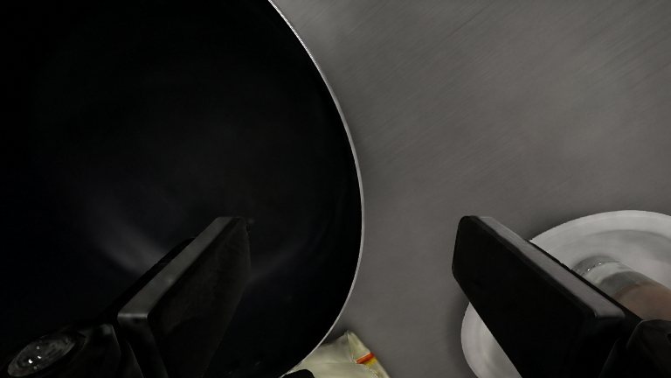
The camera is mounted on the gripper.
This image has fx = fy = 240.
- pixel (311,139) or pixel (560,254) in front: pixel (311,139)
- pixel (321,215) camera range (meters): 0.21
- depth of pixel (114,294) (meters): 0.20
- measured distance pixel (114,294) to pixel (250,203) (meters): 0.13
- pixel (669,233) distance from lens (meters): 0.20
